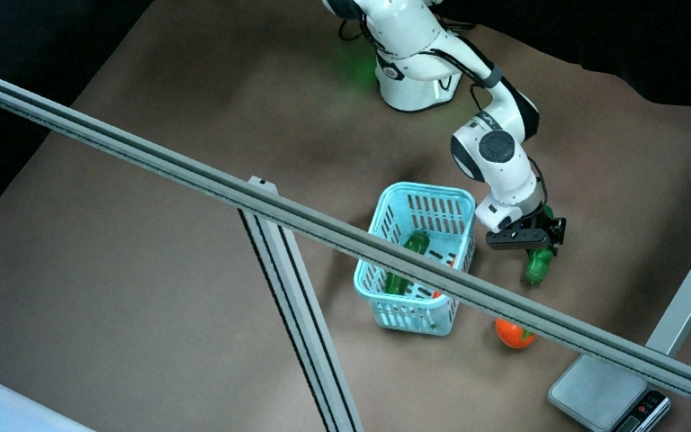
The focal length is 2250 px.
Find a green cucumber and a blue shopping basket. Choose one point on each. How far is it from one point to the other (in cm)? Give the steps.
Green cucumber: pixel (541, 265), depth ≈ 443.2 cm
Blue shopping basket: pixel (466, 202), depth ≈ 444.0 cm
Offset in the image plane ≈ 19.3 cm
Depth offset = 444.0 - 443.2 = 0.8 cm
Straight-line distance = sqrt(offset in the image plane^2 + depth offset^2) = sqrt(19.3^2 + 0.8^2) = 19.3 cm
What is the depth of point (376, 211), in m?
4.448
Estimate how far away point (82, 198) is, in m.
4.803
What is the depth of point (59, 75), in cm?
488.1
